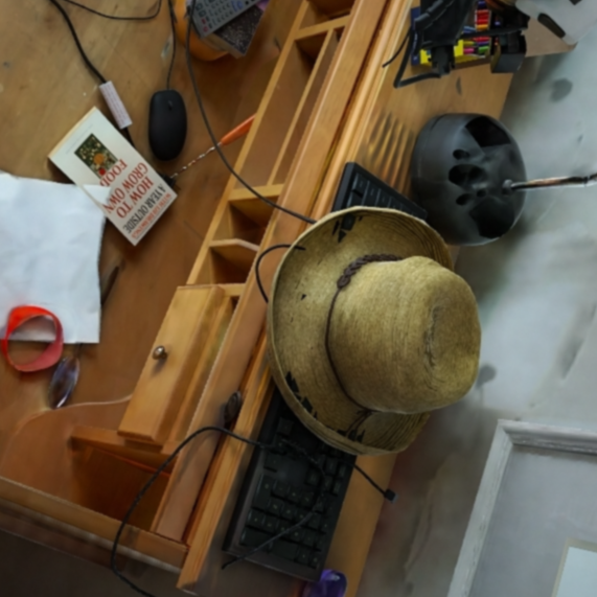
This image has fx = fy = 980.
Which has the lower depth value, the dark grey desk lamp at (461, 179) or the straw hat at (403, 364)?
straw hat
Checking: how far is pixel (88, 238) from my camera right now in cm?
137
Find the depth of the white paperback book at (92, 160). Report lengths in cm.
136
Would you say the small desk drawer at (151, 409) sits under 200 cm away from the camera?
yes
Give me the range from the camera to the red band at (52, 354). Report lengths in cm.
132
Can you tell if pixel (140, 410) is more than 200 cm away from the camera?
no
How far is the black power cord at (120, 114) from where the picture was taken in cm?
139
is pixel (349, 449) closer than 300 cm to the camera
yes
